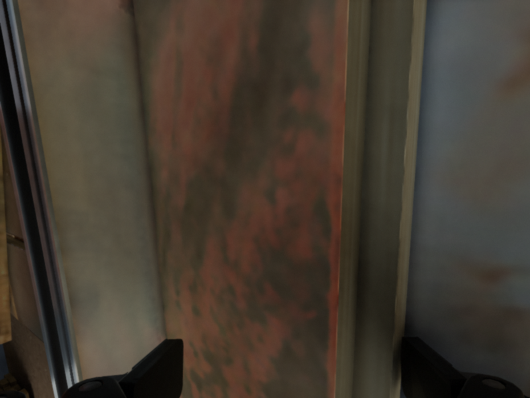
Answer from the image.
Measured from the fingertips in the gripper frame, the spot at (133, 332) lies 0.077 meters to the left, 0.004 meters up and 0.014 meters forward.
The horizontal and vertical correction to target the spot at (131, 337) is 0.078 meters to the left and 0.001 meters up.
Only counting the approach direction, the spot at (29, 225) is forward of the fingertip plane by 0.010 meters.
